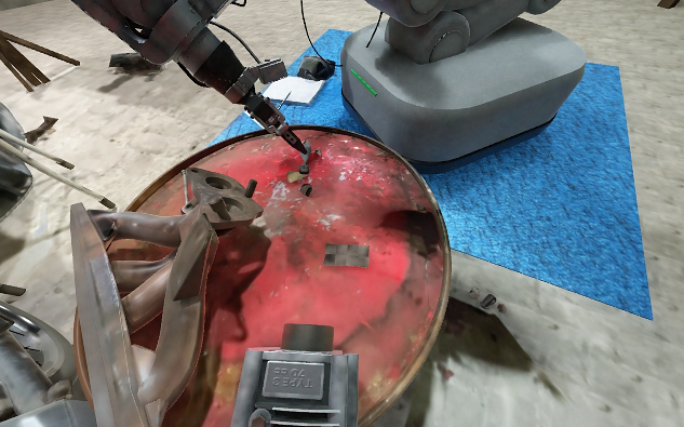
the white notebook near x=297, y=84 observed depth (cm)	103
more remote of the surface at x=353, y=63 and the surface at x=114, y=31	surface at x=353, y=63
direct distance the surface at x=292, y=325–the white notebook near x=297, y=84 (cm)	106
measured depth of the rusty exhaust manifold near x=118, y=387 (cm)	21
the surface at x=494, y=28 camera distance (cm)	62
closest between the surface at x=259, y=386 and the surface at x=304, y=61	surface at x=259, y=386
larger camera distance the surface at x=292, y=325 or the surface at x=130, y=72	surface at x=130, y=72
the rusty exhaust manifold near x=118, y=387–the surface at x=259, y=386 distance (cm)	13
